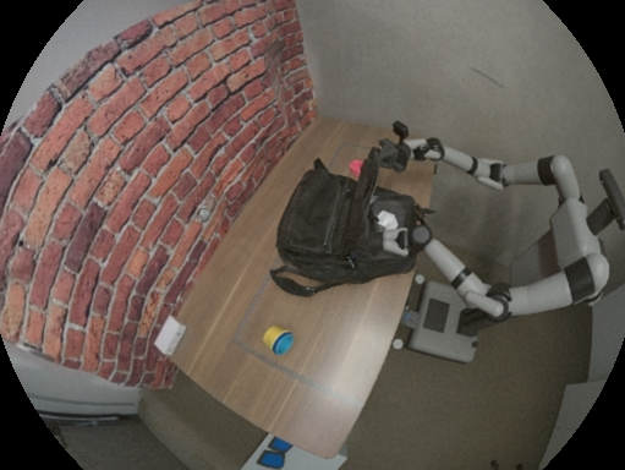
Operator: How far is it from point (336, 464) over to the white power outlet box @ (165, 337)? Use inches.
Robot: About 43.3 inches
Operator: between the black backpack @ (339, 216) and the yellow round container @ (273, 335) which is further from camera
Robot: The black backpack
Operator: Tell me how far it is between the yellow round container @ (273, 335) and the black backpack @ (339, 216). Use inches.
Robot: About 16.2 inches
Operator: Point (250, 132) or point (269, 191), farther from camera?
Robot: Point (269, 191)
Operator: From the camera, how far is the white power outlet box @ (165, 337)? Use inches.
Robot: About 25.3 inches
